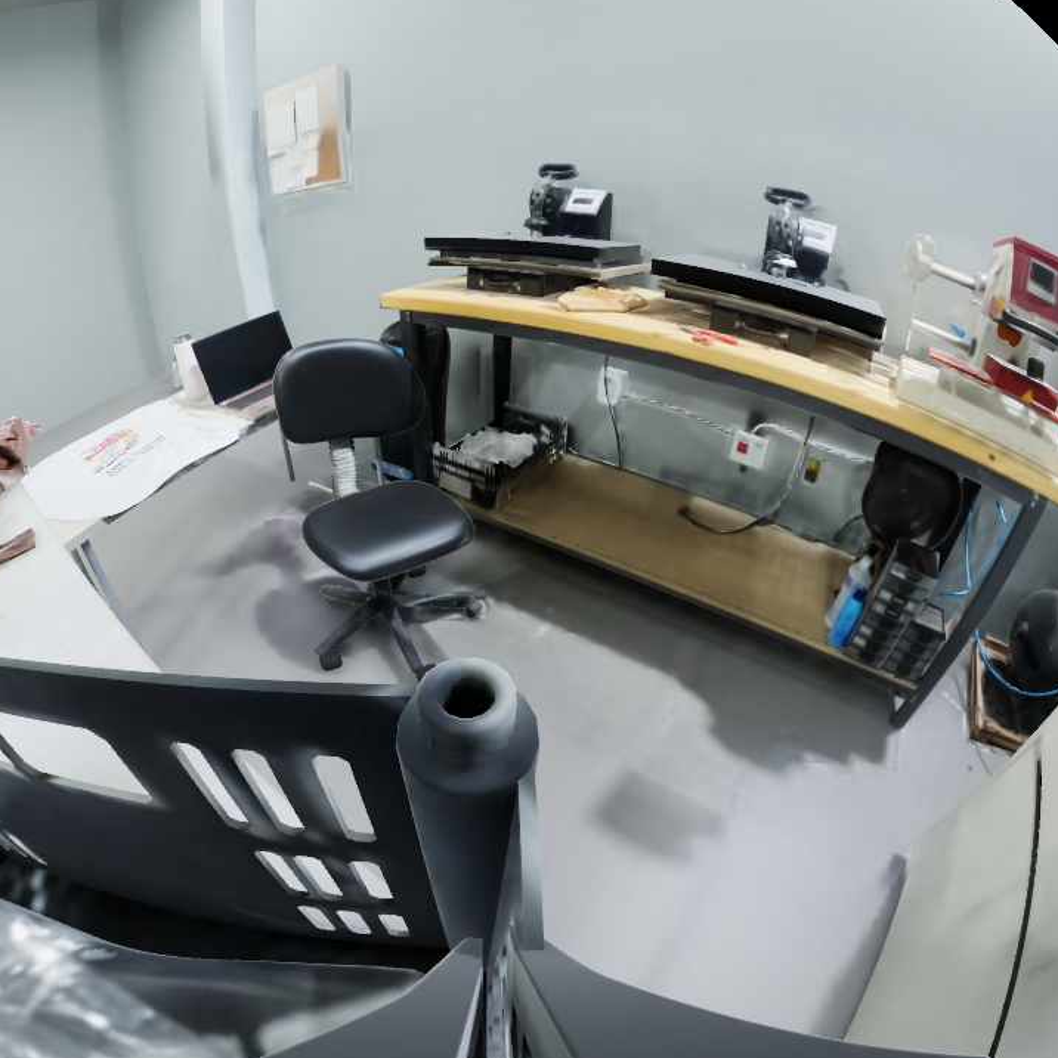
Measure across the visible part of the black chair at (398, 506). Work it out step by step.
True size ≈ 41.3 cm
Endpoints: (303, 522), (453, 498)
Apparent size = √((453 − 303)² + (522 − 498)²) = 152 px
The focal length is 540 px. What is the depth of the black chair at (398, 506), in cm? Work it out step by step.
Depth = focal length × true size / apparent size = 540 × 41.3 / 152 = 146.7 cm
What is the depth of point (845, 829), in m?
1.04
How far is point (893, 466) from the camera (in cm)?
119.8
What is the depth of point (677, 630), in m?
1.58
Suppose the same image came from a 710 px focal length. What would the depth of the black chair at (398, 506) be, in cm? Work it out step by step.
Depth = focal length × true size / apparent size = 710 × 41.3 / 152 = 192.9 cm
